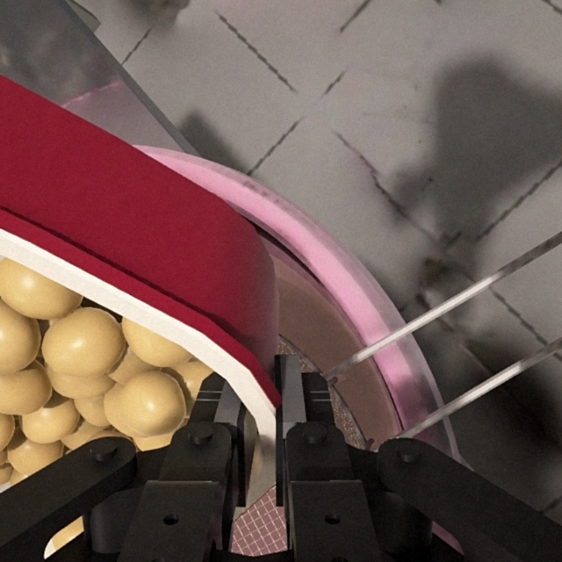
| distance, fingertips to the wire frying basket seen at (404, 331) | 3.6 in. |
| jaw tips to the dough ball seen at (84, 345) forward along the gripper's axis | 1.0 in. |
| planar fingertip move to the dough ball seen at (84, 345) | 2.2 in left / 0.1 in up. |
